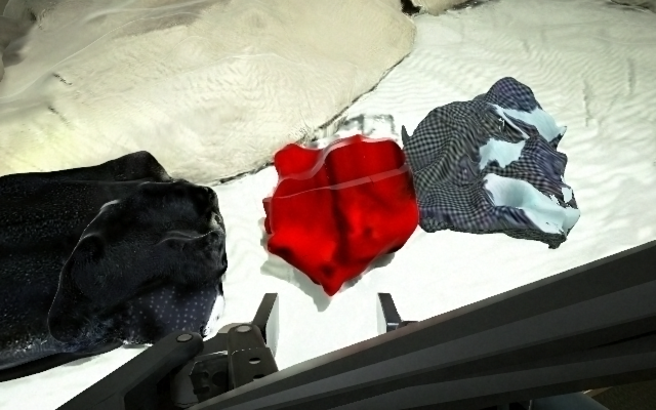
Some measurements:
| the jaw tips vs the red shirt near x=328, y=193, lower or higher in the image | lower |
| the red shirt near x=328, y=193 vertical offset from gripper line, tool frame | 41 millimetres up |
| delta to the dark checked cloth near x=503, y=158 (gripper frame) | 244 millimetres to the right, 79 millimetres up, 347 millimetres forward |
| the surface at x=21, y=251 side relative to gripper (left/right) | left |
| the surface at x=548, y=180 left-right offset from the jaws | 285 millimetres to the right |
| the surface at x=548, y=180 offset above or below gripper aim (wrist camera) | 50 millimetres up |
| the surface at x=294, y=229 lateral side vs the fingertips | left |
